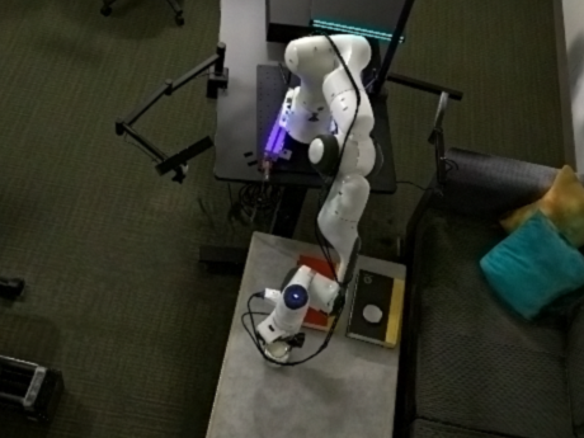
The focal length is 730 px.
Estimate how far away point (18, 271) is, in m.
2.839
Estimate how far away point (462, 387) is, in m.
2.423
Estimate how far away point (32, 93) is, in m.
3.338
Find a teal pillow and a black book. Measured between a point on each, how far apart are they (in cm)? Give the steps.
Teal pillow: at (542, 274), depth: about 247.4 cm
Black book: at (386, 334), depth: about 238.1 cm
Difference in the image plane: about 57.0 cm
Depth difference = 247.4 - 238.1 = 9.3 cm
Distance = sqrt(difference in the image plane^2 + depth difference^2) = sqrt(57.0^2 + 9.3^2) = 57.8 cm
